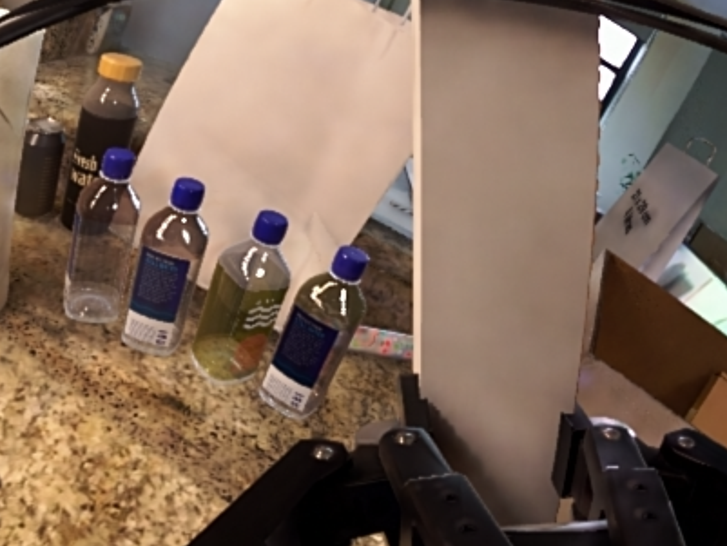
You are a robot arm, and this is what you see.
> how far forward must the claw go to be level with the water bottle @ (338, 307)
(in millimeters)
319 mm.
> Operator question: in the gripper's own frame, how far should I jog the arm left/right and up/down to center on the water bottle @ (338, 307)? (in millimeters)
Left: 65 mm; down: 65 mm.
